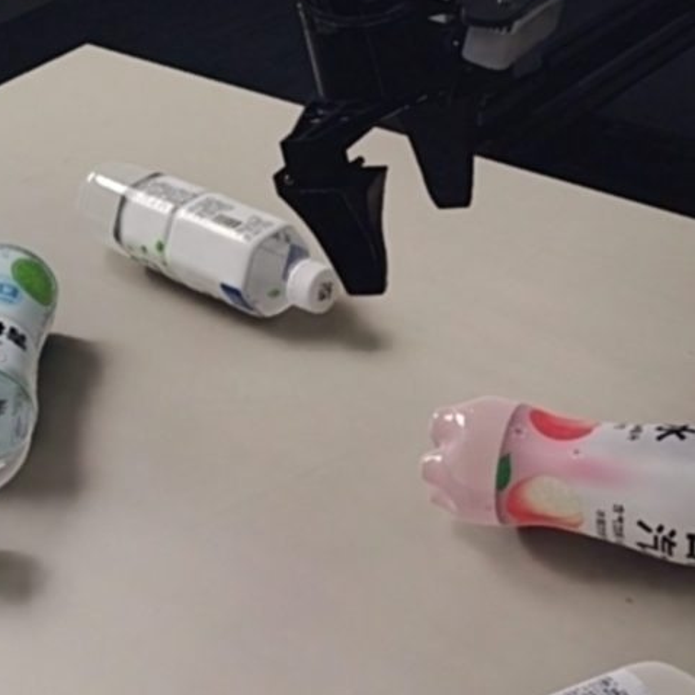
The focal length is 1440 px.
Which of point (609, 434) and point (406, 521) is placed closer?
point (609, 434)

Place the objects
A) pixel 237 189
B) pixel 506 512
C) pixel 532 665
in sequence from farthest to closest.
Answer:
pixel 237 189
pixel 506 512
pixel 532 665

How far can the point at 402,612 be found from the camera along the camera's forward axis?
0.697 metres

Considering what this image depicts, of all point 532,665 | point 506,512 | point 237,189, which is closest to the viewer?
point 532,665

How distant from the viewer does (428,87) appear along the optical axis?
698 mm

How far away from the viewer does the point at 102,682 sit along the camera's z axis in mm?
678

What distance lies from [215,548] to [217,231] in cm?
24.0

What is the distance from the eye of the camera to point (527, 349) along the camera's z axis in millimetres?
870

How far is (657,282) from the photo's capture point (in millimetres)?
916

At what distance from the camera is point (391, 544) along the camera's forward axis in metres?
0.738

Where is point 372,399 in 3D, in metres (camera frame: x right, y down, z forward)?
(0.015, 0.030, 0.844)

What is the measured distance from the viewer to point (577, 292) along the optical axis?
916 millimetres

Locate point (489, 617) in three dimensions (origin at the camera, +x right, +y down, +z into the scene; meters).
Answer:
(0.068, 0.130, 0.689)

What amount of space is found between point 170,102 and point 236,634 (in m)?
0.633

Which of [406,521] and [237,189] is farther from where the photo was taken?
[237,189]

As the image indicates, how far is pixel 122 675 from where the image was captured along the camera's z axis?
0.680 m

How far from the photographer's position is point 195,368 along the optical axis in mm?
887

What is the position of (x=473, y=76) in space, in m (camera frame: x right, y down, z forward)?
(0.066, -0.143, 0.766)

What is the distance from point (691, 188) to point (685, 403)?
34.8 centimetres

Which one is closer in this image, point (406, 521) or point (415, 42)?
point (415, 42)

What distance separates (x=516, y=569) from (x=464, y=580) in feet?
0.089

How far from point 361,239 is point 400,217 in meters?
0.320

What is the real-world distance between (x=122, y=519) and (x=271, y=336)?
0.599ft
